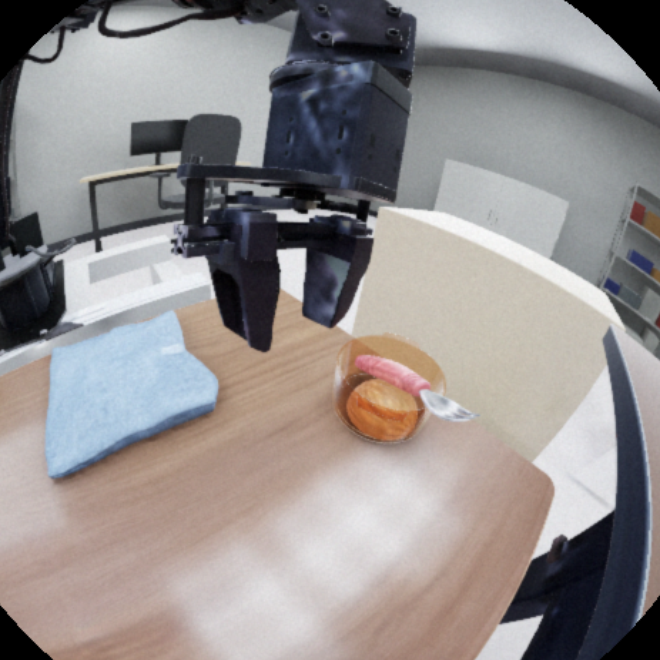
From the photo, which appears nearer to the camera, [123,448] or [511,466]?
[123,448]

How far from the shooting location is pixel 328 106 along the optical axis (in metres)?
0.07

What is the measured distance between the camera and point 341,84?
0.07m

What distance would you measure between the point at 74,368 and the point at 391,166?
0.27 meters

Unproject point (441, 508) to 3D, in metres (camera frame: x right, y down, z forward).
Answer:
(0.074, 0.116, 0.154)

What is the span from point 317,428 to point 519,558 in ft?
0.58

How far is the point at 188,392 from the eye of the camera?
18.5 cm

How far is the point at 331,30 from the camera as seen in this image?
0.197 ft

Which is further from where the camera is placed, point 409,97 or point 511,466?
point 511,466

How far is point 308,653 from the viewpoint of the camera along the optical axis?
73 mm

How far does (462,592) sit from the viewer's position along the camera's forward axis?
103 millimetres

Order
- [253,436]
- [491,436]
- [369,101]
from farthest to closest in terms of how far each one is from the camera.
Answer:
[491,436] → [253,436] → [369,101]

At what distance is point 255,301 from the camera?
0.313 ft

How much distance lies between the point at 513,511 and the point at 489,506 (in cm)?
2.3

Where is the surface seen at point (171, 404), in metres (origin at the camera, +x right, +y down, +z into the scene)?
(-0.108, 0.050, 0.171)

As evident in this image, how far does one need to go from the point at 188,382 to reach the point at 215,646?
17.4cm

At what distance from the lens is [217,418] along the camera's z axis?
190 mm
